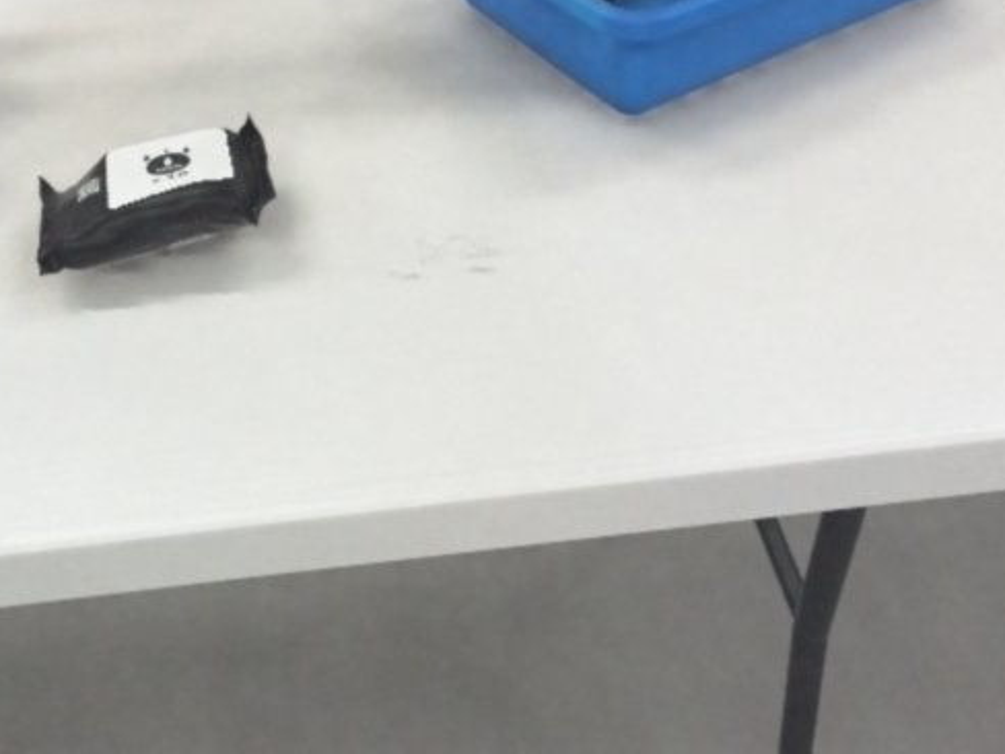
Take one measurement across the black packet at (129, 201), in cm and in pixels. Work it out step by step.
Actual span ≈ 12.3 cm
Edges: (39, 225), (267, 165)
Apparent span = sqrt((267 - 39)^2 + (225 - 165)^2) = 236 px
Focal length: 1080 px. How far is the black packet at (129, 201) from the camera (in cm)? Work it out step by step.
Depth = focal length * actual span / apparent span = 1080 * 12.3 / 236 = 56.3 cm
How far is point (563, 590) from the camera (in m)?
1.25
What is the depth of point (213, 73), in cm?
72.0
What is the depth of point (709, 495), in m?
0.45
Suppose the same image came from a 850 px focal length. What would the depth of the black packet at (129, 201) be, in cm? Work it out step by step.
Depth = focal length * actual span / apparent span = 850 * 12.3 / 236 = 44.3 cm
